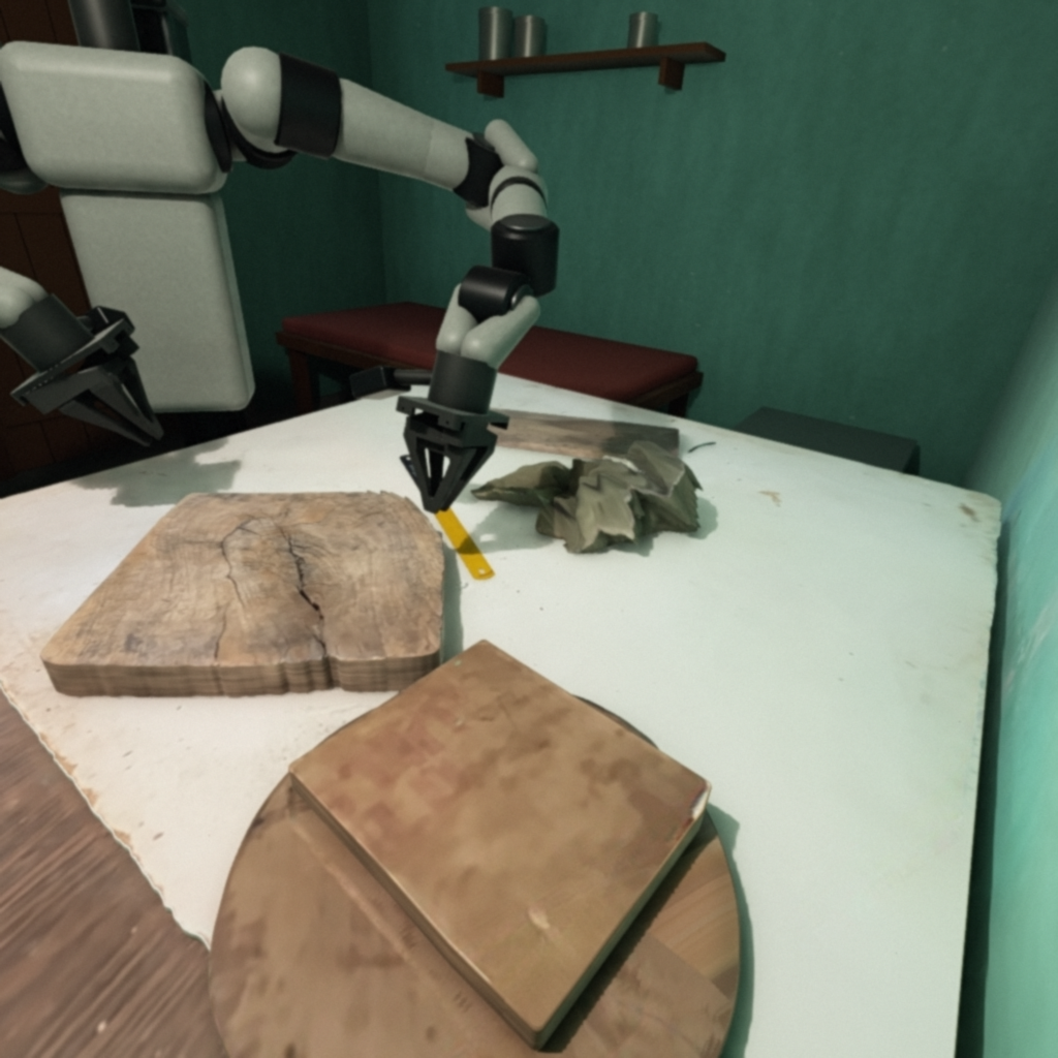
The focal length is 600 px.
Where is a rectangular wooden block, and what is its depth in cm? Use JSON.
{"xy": [496, 863], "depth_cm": 29.8}
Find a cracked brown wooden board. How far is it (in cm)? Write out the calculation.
Location: (344, 627)
Endpoints: (87, 597), (445, 590)
Span in pixels = √((445 − 87)² + (597 − 590)²) = 358 px
Actual span ≈ 28.4 cm
Distance = focal length × actual span ÷ span in pixels = 600 × 28.4 ÷ 358 = 47.6 cm
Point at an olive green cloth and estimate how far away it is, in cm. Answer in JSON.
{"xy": [600, 500], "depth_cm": 62.3}
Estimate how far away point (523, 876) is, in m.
0.29
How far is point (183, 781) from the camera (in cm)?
37.7
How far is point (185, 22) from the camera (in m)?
0.81
